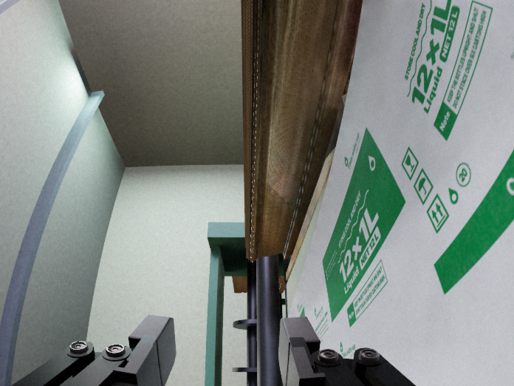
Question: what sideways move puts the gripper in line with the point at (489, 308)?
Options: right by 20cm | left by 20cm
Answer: right by 20cm

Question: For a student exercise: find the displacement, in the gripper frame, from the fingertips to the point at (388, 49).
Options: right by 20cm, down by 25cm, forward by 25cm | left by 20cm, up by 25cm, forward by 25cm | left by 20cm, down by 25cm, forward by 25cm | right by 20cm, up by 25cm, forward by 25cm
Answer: right by 20cm, up by 25cm, forward by 25cm

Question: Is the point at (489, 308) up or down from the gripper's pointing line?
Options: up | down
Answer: down

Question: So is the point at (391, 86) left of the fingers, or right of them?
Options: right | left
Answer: right

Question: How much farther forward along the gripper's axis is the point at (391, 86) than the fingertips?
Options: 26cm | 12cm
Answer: 26cm

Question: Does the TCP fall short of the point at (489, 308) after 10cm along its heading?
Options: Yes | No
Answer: No

